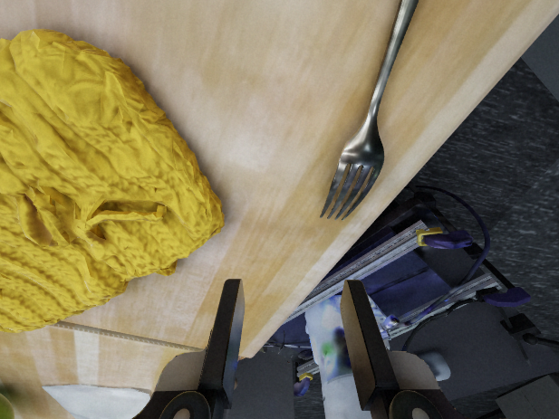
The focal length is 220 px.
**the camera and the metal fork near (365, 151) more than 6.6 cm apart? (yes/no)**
yes

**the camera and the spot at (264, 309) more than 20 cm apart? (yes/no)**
yes

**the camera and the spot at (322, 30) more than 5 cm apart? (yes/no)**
yes

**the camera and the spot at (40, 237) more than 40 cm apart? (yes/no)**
no

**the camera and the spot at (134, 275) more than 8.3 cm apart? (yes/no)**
yes

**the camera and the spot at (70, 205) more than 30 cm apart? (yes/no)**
no

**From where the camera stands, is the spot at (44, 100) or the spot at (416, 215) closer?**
the spot at (44, 100)

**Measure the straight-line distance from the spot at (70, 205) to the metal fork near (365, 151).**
19 cm

